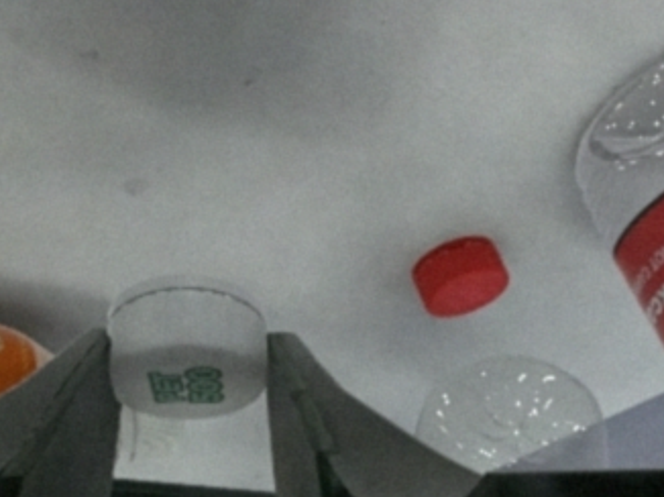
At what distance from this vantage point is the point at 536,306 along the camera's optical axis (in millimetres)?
337

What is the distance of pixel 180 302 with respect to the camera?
0.425 feet

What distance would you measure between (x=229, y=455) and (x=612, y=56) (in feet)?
0.85

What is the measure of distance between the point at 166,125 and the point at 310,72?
1.46 inches

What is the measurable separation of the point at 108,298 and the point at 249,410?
0.407 feet

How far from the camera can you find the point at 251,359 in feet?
0.43

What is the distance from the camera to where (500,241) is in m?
0.28

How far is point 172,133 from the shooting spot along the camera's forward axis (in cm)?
18.9

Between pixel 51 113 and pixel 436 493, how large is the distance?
0.14 metres

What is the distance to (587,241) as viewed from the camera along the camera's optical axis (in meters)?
0.30

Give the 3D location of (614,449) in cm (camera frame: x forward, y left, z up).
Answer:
(59.0, -20.5, -15.1)

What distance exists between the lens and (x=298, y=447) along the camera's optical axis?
99mm

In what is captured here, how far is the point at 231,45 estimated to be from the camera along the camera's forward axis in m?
0.17

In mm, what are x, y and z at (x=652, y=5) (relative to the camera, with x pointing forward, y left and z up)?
(206, -78, 60)
